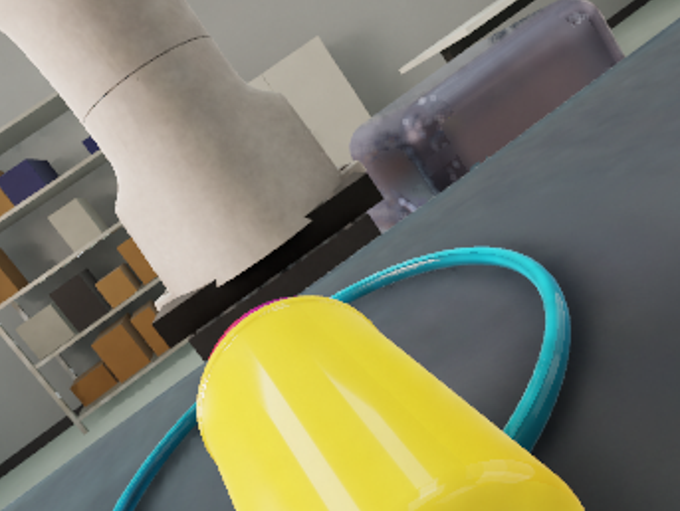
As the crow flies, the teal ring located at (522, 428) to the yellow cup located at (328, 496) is 0.051 m.
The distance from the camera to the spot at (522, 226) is 0.188 m.
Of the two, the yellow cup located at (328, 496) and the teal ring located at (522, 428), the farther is the teal ring.
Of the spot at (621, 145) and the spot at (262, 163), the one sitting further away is the spot at (262, 163).
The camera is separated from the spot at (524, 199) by 0.209 m.
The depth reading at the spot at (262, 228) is 0.351 m.
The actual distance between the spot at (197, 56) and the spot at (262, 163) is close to 0.081 m.
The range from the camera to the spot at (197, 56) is 0.351 m.
